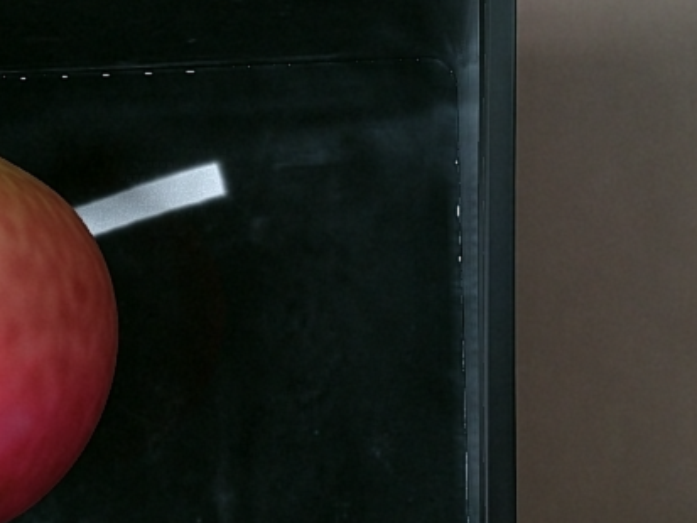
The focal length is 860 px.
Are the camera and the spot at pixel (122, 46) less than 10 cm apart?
No
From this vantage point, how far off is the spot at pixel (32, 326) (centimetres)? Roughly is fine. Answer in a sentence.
The camera depth at the spot at pixel (32, 326) is 16 cm.
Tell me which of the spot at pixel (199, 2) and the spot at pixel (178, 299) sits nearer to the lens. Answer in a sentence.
The spot at pixel (199, 2) and the spot at pixel (178, 299) differ in depth, and the closer of them is the spot at pixel (199, 2).
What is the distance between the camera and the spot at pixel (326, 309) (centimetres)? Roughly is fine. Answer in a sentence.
The spot at pixel (326, 309) lies at roughly 20 cm from the camera.
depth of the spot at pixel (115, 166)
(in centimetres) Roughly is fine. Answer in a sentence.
In camera coordinates, the spot at pixel (115, 166) has a depth of 21 cm.
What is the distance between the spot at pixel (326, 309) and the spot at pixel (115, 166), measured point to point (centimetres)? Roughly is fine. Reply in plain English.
Straight-line distance, the spot at pixel (326, 309) to the spot at pixel (115, 166): 6 cm.
